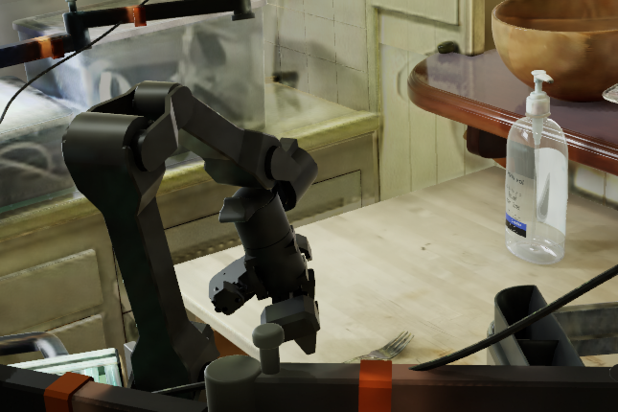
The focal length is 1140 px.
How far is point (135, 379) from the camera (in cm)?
113.6
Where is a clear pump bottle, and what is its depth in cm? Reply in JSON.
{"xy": [535, 191], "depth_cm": 154.9}
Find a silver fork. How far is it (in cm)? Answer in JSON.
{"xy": [387, 352], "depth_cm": 140.8}
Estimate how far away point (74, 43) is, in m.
1.587
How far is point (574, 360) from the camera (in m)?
1.072
